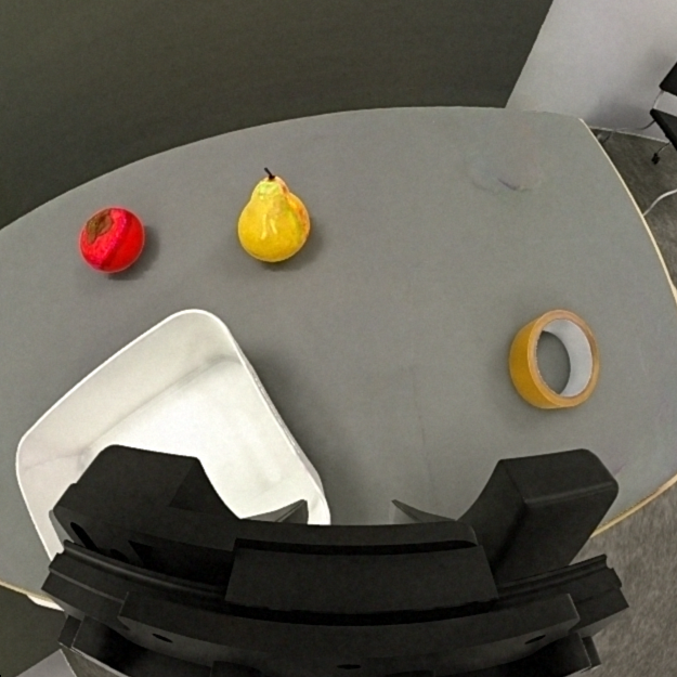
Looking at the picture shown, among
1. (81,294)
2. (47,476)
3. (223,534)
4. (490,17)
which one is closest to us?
(223,534)

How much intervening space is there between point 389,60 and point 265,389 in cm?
117.7

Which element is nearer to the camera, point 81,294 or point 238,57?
point 81,294

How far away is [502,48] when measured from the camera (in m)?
0.835

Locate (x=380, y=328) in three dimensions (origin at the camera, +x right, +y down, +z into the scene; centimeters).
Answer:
(4.2, -1.0, 33.7)

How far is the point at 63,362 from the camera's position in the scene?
1.103 feet

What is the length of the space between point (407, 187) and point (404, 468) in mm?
314

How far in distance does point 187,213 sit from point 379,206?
23.4 cm

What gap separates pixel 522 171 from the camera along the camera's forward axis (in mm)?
387

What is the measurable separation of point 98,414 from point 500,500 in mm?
356

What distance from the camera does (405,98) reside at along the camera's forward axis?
1.080 metres

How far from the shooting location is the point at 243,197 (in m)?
0.381

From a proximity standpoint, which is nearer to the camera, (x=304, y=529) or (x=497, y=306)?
(x=304, y=529)

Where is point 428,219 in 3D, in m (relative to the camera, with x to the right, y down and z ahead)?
(0.102, -0.137, 0.367)

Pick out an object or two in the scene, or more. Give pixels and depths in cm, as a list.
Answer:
- red persimmon (118, 247): 31.5 cm
- yellow tape (583, 381): 28.4 cm

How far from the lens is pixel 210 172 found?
1.292ft

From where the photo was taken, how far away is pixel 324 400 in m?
0.321

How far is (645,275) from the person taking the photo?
0.347 m
